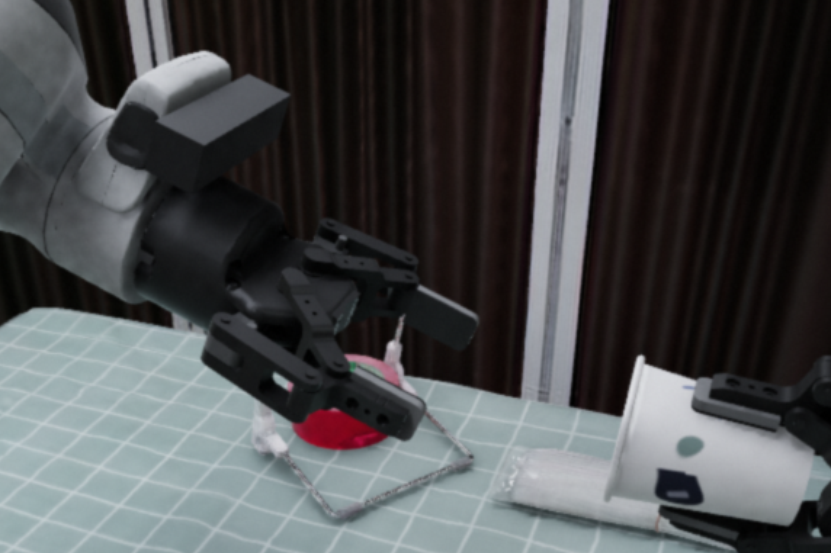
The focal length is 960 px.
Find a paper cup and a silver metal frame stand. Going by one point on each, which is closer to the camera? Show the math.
Paper cup: at (759, 473), depth ≈ 42.9 cm
Silver metal frame stand: at (266, 436), depth ≈ 84.9 cm
Depths: 42.9 < 84.9
Closer to the camera: paper cup
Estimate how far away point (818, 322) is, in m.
0.980
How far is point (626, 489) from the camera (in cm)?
45.4
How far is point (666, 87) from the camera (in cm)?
90.0
